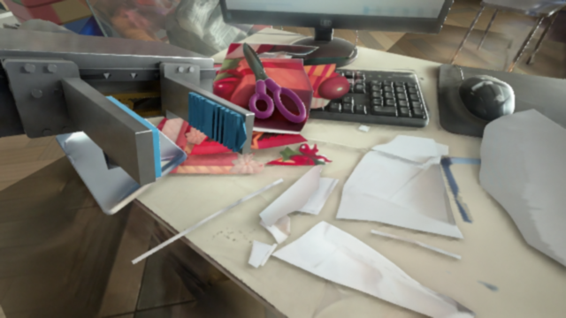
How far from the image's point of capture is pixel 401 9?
1.597 ft

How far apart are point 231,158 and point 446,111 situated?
34.0 centimetres

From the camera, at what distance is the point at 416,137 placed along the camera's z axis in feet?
1.19

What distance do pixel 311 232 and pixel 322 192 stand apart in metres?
0.06

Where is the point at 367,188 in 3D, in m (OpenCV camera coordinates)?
(0.101, 0.035, 0.305)

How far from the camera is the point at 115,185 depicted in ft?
1.04

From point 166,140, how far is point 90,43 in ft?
0.65

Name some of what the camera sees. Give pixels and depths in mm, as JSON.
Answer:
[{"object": "flat white paper offcut", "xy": [377, 185], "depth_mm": 308}, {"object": "black keyboard", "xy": [384, 104], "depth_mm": 403}, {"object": "purple scissors", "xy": [272, 85], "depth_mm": 410}, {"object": "pointed white paper offcut", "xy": [325, 251], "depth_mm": 254}]

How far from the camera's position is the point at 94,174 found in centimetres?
33.4

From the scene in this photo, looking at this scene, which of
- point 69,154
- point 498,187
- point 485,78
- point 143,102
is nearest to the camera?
point 143,102

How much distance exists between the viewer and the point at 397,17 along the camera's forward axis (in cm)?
50.0

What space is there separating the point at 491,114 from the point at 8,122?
1.644ft

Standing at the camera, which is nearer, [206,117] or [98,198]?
[206,117]

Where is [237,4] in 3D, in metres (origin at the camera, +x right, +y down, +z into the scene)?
(-0.097, -0.327, 0.540)

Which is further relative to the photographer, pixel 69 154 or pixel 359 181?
pixel 69 154

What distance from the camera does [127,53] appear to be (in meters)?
0.16

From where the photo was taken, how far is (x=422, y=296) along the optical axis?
22.2 cm

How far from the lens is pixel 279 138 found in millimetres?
355
